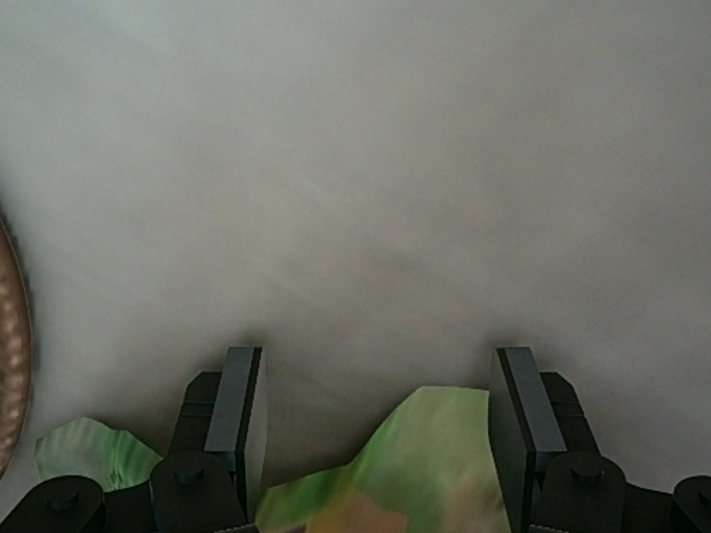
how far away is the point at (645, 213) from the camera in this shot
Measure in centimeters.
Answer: 19.6 centimeters.
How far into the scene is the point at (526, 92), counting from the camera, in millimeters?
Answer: 185 millimeters.
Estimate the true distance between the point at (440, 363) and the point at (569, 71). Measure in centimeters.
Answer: 6.6 centimeters.
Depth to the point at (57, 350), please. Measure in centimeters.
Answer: 21.0 centimeters.
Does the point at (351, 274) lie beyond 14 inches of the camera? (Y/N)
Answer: N.
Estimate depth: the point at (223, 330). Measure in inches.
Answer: 8.2 inches.
